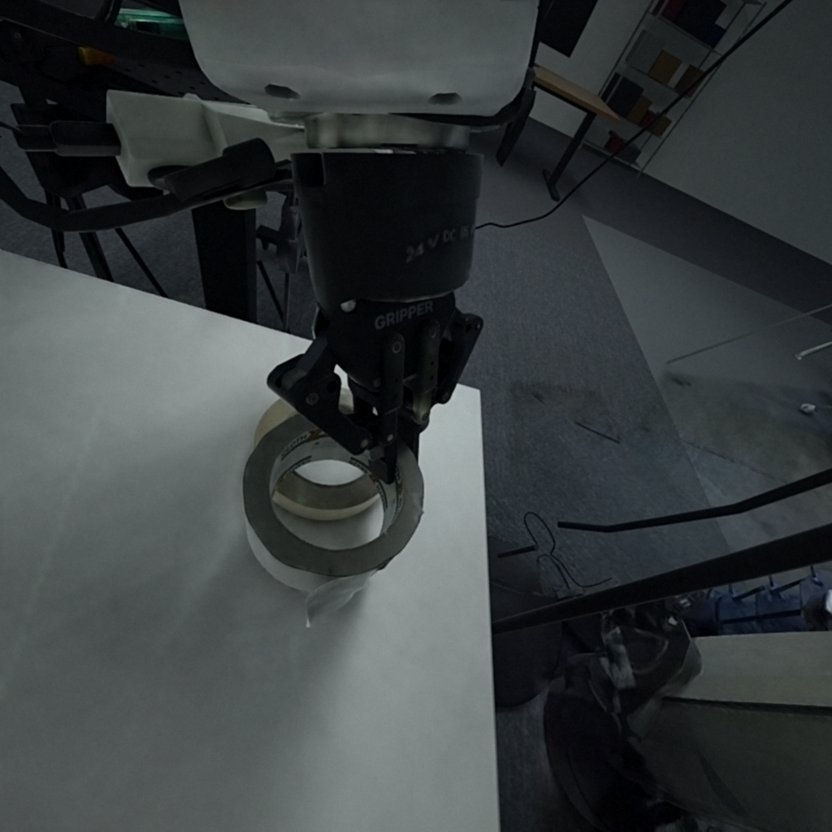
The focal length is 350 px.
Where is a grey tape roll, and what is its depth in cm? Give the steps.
Pixel: (287, 454)
Edge pixels: (255, 555), (407, 445)
Size in the image = sqrt((407 - 255)^2 + (555 - 445)^2) = 188 px
Real size: about 10.5 cm
Distance = focal length * real size / size in the image = 350 * 10.5 / 188 = 19.5 cm
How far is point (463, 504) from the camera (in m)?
0.324
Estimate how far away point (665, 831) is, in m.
0.761
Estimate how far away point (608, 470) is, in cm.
149.3
